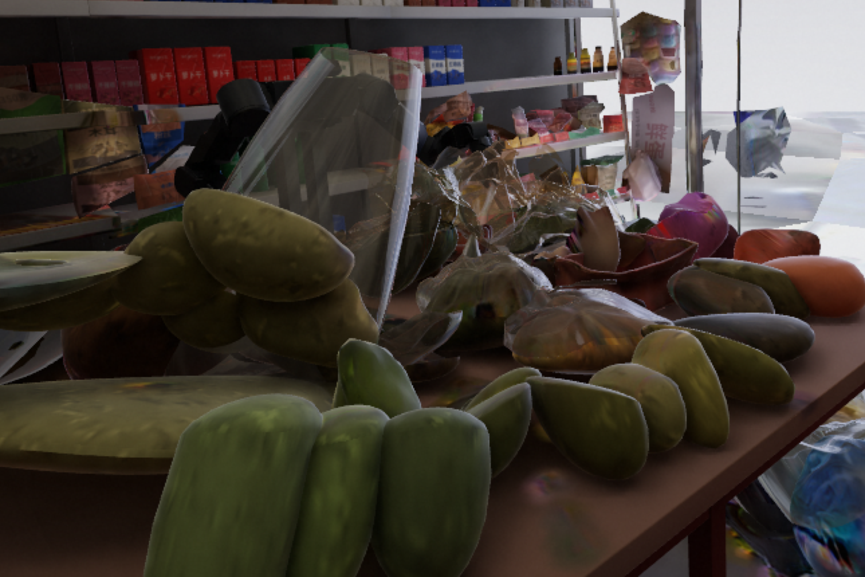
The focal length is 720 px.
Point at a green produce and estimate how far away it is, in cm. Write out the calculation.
Pixel: (247, 473)
Edge pixels: (169, 473), (300, 505)
Size in pixels = sqrt((300 - 169)^2 + (505 - 473)^2) = 135 px
Physical size ≈ 12.6 cm
Distance from the camera = focal length * physical size / size in pixels = 720 * 12.6 / 135 = 67.2 cm
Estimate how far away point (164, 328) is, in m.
1.198
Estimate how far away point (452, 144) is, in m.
2.278
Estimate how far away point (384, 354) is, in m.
1.069
